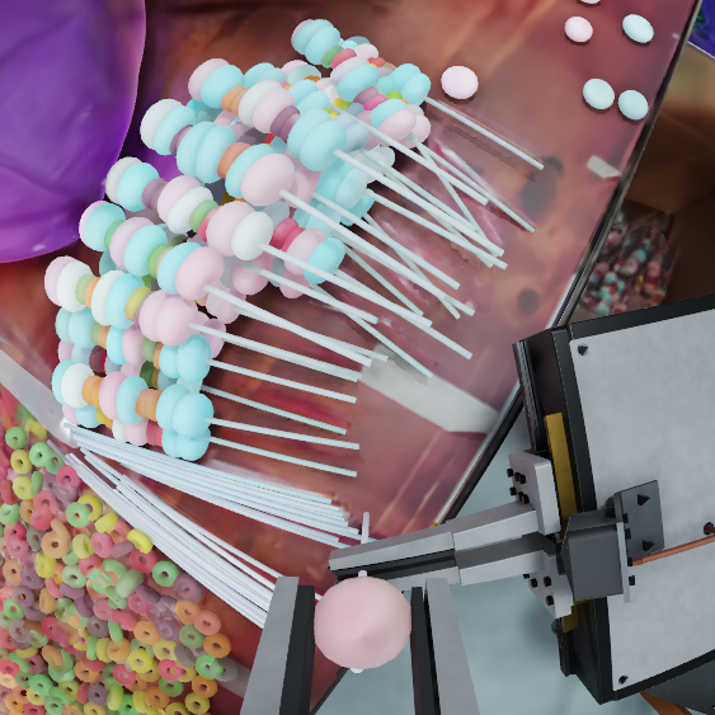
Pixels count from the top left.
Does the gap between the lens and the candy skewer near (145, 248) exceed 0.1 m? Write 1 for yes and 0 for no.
1

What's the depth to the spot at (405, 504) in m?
0.302

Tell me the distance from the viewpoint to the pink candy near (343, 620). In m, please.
0.090

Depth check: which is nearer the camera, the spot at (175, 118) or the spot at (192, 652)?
spot at (175, 118)

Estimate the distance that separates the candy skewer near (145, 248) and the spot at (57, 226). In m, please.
0.093

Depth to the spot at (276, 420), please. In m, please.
0.307

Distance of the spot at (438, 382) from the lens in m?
0.306

